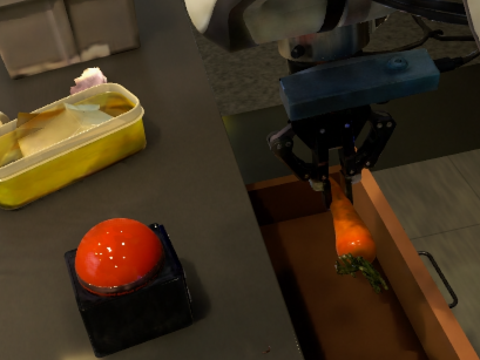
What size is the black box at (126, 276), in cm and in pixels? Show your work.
Physical size ~ 13.2 cm
Endpoints: (106, 220), (149, 339)
Size in pixels = sqrt((149 - 106)**2 + (339 - 220)**2) = 127 px
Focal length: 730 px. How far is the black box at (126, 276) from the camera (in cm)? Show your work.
Distance from the camera = focal length * physical size / size in pixels = 730 * 13.2 / 127 = 75.9 cm
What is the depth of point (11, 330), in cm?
79.8
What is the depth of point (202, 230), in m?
0.89
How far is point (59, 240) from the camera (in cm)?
90.6
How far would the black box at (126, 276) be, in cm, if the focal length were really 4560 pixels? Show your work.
Distance from the camera = focal length * physical size / size in pixels = 4560 * 13.2 / 127 = 474.0 cm
